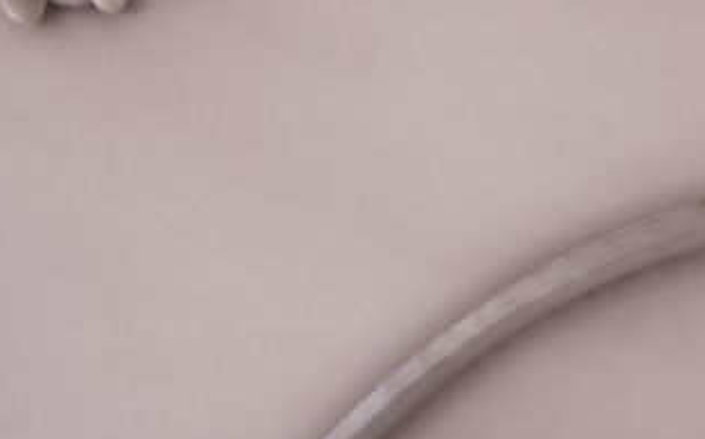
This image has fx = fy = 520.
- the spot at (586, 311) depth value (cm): 12.6
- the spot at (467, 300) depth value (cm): 13.9
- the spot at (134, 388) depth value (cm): 16.9
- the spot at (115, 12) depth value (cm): 19.0
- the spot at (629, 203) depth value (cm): 12.5
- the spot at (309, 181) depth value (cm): 16.0
